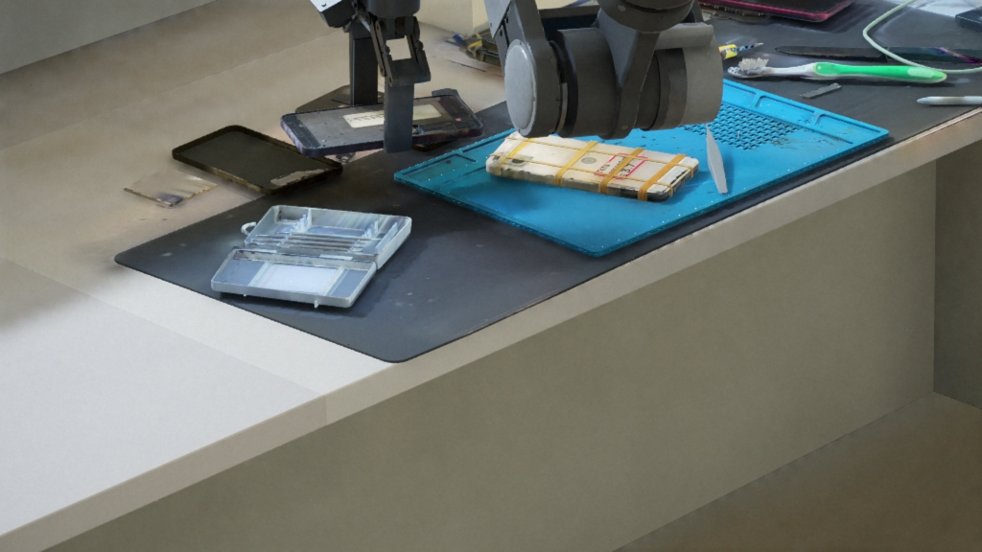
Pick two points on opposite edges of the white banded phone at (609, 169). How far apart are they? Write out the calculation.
Physical size ≈ 16.3 cm
Edges: (494, 152), (687, 181)
Apparent size = √((687 − 494)² + (181 − 152)²) = 195 px
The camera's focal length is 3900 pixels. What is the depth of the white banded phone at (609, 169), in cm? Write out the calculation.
Depth = focal length × physical size / apparent size = 3900 × 16.3 / 195 = 326.0 cm
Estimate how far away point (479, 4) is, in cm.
341.4
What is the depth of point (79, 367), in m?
2.82
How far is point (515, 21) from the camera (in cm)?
279.0
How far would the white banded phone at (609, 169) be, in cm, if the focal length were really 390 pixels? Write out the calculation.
Depth = focal length × physical size / apparent size = 390 × 16.3 / 195 = 32.6 cm
